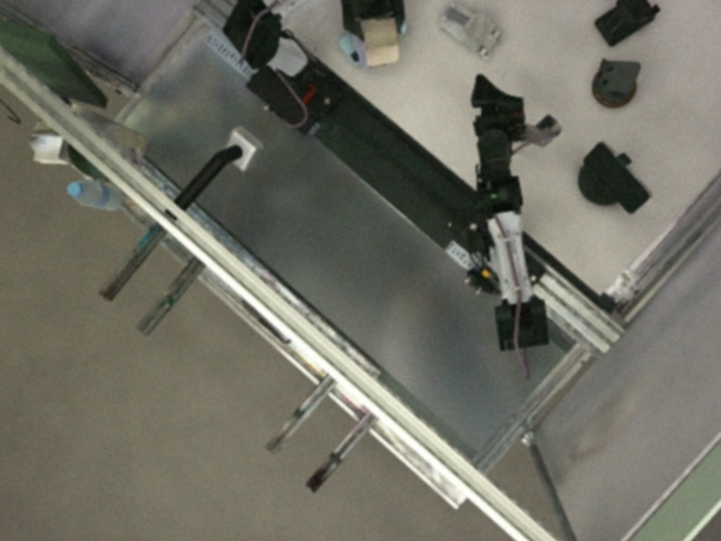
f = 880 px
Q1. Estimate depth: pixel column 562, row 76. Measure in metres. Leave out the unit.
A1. 1.96

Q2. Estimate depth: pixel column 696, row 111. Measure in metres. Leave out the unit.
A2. 1.92

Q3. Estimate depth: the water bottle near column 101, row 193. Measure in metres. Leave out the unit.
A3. 1.97

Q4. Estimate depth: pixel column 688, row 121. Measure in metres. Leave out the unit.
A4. 1.92

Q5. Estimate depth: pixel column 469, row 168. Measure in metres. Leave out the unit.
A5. 1.98

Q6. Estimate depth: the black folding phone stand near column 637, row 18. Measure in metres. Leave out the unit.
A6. 1.83

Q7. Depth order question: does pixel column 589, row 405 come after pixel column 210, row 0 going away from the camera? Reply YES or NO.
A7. NO.

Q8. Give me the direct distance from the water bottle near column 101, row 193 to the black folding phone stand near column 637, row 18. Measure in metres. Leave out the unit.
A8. 1.21

